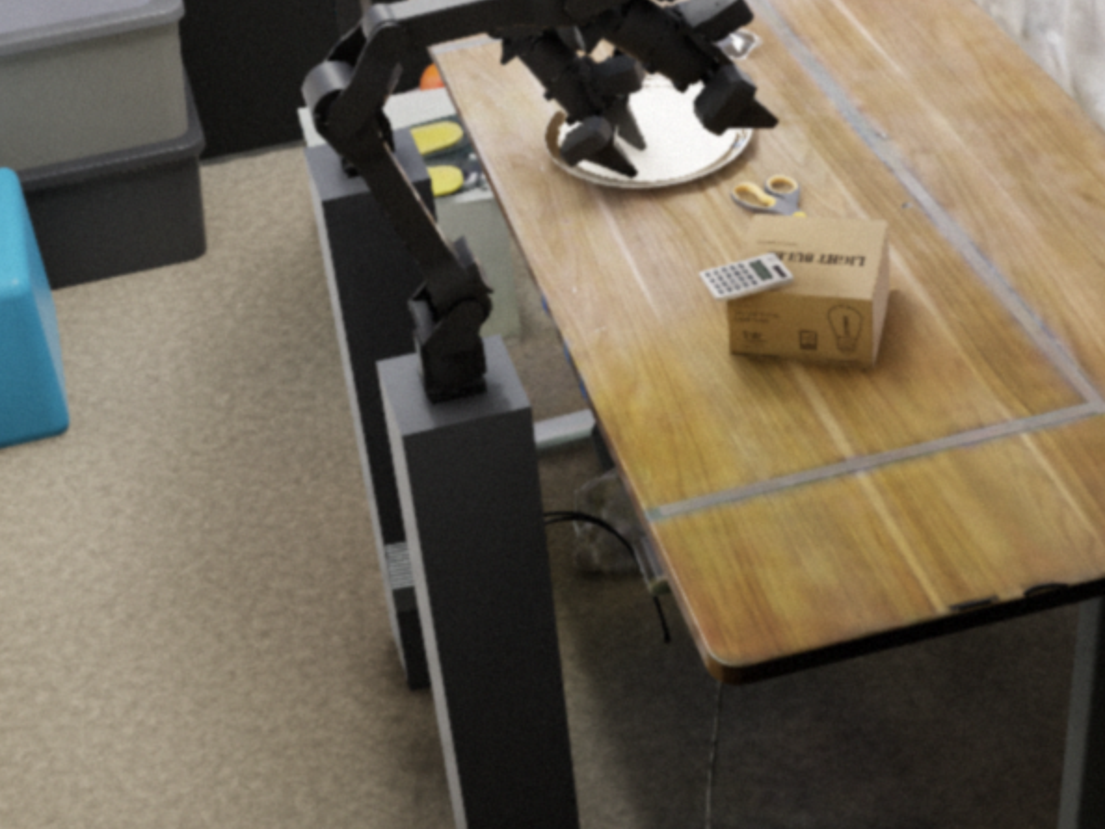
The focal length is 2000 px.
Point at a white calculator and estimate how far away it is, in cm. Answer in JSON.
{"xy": [737, 277], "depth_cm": 209.2}
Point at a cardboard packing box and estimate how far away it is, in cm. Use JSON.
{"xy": [851, 253], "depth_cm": 212.1}
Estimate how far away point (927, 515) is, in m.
1.911
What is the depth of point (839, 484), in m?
1.958
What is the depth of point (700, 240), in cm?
232.6
